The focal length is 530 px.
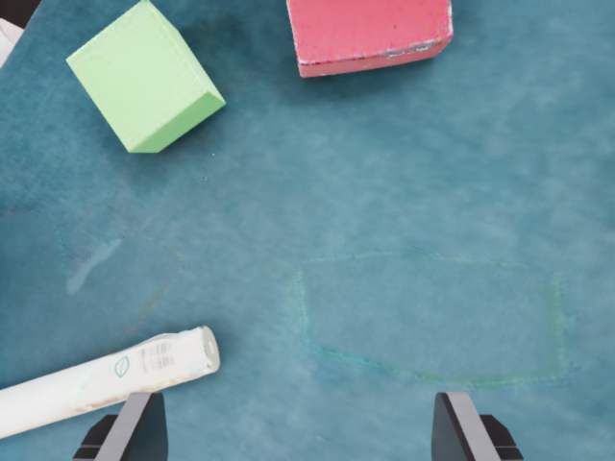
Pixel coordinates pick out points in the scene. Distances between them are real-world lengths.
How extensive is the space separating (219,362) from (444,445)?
0.329 m

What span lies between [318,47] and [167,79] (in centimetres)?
10.5

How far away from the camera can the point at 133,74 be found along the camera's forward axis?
351 mm

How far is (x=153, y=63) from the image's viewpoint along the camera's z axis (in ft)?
1.148

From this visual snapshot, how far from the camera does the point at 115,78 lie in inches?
13.82

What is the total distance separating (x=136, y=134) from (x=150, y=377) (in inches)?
7.25

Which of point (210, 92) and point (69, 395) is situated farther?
point (69, 395)

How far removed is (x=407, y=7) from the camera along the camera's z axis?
364 mm

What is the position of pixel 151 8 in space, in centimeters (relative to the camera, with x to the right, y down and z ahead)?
(-10.2, -14.6, 34.6)

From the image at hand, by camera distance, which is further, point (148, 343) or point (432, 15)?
point (148, 343)

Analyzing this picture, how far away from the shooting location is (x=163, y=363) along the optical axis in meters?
0.404

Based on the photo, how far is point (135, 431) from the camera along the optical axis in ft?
0.369

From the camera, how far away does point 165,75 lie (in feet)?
1.150

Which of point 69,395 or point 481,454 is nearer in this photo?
point 481,454

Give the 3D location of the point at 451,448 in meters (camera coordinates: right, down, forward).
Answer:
(0.032, 0.048, 0.116)

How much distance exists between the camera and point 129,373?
1.330ft

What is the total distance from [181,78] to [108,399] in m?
0.249
